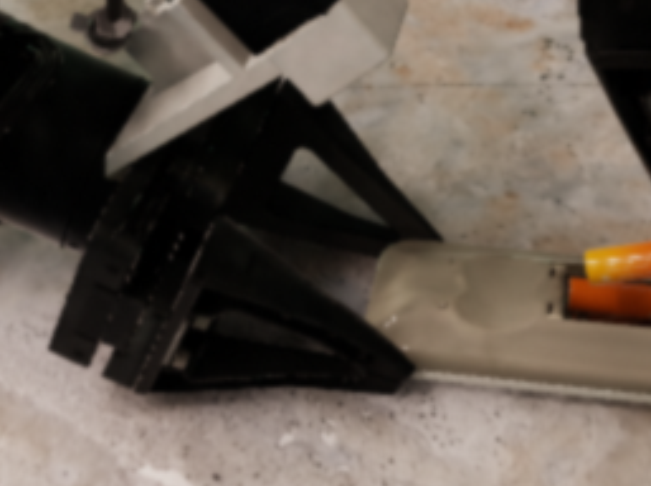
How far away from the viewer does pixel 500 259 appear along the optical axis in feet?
1.056

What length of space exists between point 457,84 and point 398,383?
16.3cm

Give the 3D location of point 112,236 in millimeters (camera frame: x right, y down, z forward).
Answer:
(-55, -2, 261)

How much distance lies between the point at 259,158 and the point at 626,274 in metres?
0.125

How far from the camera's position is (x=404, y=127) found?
1.328 feet

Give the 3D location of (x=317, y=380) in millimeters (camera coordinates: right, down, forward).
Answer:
(-2, 42, 314)

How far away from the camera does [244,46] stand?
9.86 inches

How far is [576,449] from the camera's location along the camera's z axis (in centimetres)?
29.4

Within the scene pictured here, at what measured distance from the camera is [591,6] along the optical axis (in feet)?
0.644

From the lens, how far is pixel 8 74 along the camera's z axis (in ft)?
0.926

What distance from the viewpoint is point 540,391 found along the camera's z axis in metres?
0.303

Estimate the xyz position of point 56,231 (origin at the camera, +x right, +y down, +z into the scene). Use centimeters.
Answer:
(-7.9, -0.4, 29.8)

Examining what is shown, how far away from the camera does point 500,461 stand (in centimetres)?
29.4

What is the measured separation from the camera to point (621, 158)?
378 millimetres
